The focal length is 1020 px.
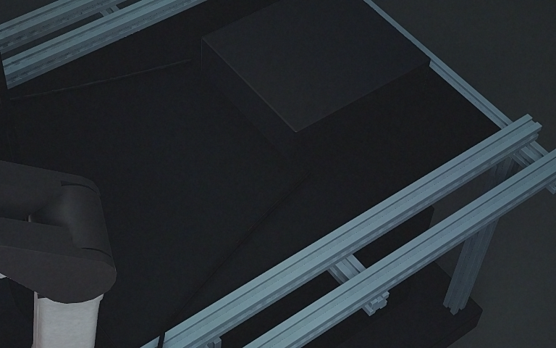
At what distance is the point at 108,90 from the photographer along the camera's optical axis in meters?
1.537

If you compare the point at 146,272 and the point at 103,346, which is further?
the point at 103,346

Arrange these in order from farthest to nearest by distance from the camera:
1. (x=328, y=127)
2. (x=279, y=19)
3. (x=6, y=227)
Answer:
(x=279, y=19), (x=328, y=127), (x=6, y=227)

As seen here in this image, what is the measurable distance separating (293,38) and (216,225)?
0.324m

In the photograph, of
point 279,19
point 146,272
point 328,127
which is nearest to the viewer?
point 146,272

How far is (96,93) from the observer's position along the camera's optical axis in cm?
153.3

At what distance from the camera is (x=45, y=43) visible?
1558 mm

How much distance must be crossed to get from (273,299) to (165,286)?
0.141 metres

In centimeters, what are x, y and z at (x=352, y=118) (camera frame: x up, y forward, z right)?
(8.1, 149.1, 10.9)

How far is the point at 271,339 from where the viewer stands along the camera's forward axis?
4.141 feet

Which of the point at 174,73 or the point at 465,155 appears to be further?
the point at 174,73

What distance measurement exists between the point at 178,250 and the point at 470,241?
23.71 inches

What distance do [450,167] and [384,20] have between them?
26.9 centimetres

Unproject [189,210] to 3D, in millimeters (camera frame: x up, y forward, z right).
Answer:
(-50, 1405, -122)

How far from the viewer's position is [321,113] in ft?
4.726

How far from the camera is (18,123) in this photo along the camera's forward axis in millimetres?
1485

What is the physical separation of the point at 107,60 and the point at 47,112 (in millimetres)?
135

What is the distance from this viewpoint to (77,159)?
1449 mm

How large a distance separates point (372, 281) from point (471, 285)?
0.576m

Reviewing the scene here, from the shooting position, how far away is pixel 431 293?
192.7cm

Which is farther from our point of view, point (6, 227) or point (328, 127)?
point (328, 127)

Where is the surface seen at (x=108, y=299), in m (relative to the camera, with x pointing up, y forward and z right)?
(-0.159, 1.307, -0.217)

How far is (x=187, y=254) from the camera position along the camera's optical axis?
53.48 inches
